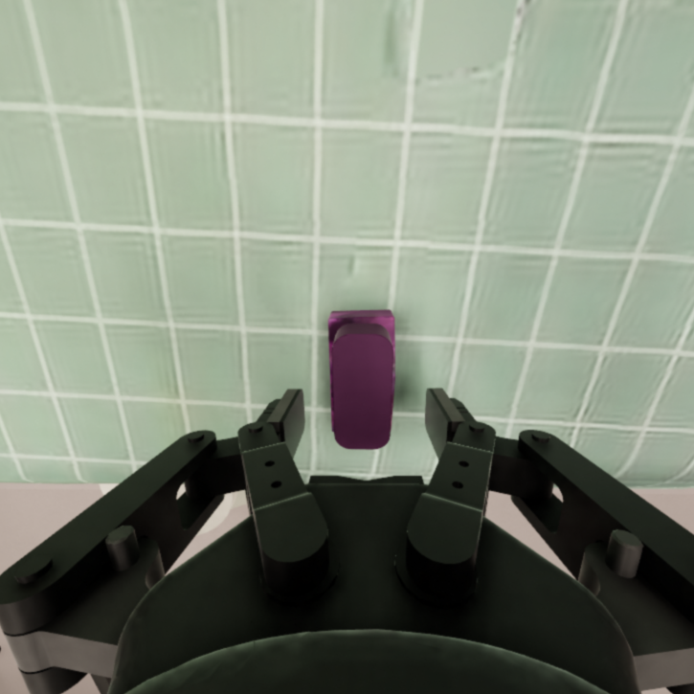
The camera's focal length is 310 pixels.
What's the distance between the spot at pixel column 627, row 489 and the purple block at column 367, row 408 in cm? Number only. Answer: 9.0
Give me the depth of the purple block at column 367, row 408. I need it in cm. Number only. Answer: 14.0
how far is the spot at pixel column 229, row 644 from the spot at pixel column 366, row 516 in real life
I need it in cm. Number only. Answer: 3.3
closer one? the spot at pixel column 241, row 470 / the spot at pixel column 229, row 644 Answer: spot at pixel column 229, row 644
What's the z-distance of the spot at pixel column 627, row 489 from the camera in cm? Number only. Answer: 7.4
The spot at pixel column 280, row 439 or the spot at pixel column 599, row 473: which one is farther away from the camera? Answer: spot at pixel column 280, row 439
